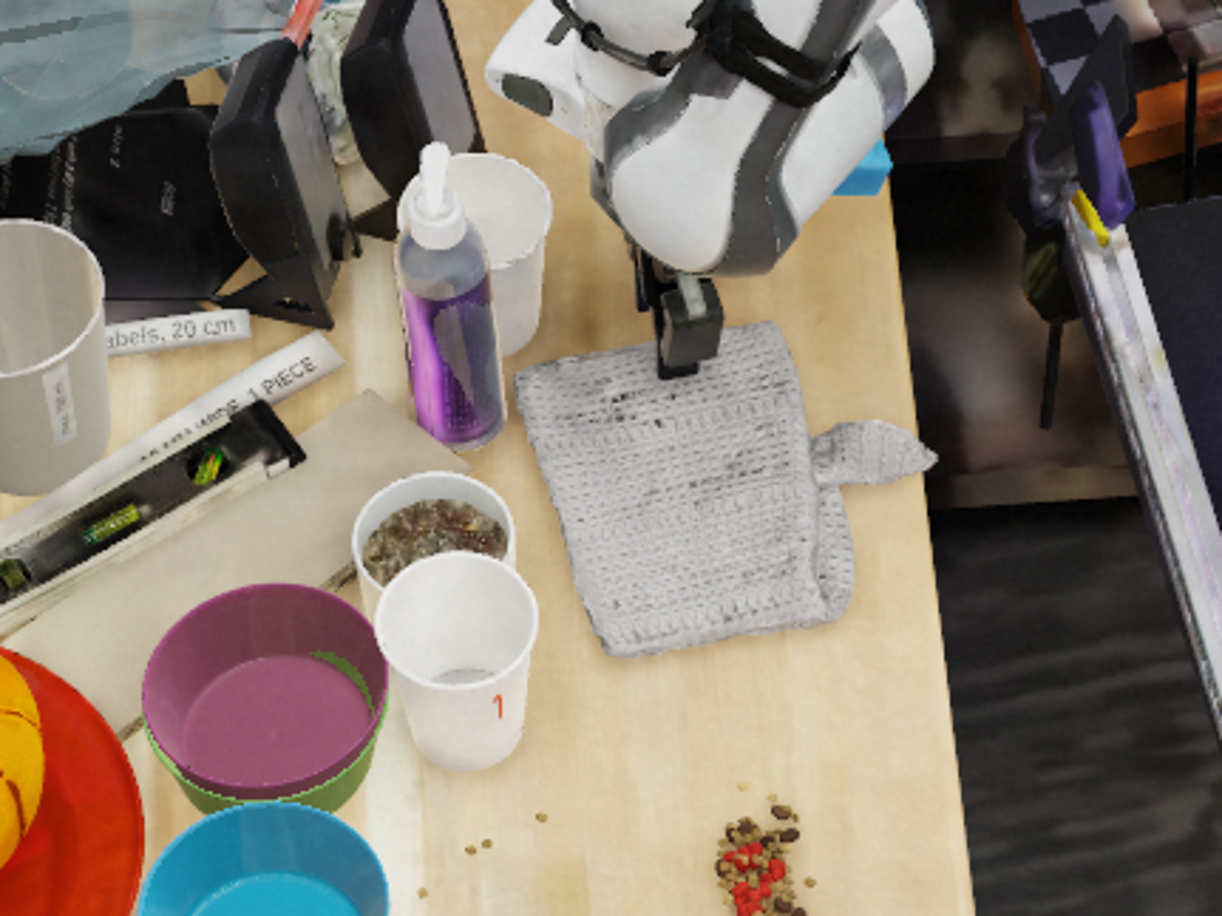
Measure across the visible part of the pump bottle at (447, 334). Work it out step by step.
Physical span: about 4.7 cm
Edges: (403, 340), (495, 329)
Span in pixels = sqrt((495 - 403)^2 + (340 - 329)^2) = 93 px
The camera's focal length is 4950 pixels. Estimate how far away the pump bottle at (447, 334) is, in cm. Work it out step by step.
Distance = focal length * physical span / span in pixels = 4950 * 4.7 / 93 = 250.2 cm
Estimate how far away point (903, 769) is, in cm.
241.2
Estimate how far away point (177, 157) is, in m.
2.638
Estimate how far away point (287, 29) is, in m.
2.578
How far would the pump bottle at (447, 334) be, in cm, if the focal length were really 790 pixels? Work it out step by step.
Distance = focal length * physical span / span in pixels = 790 * 4.7 / 93 = 39.9 cm
